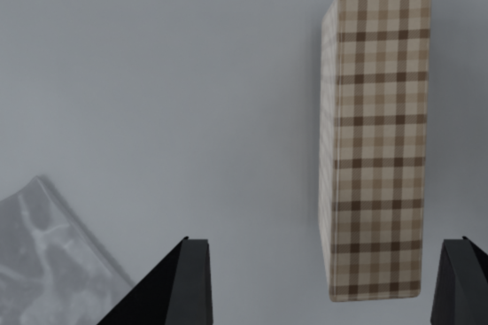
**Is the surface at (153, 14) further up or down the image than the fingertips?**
The surface at (153, 14) is further up in the image.

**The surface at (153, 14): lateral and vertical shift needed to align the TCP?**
About 2.8 inches to the left and 0.5 inches up.

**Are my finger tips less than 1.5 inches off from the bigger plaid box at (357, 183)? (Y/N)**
N

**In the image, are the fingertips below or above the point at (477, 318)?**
In the image, the fingertips are above the point at (477, 318).

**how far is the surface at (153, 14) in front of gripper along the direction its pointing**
About 6.9 inches.

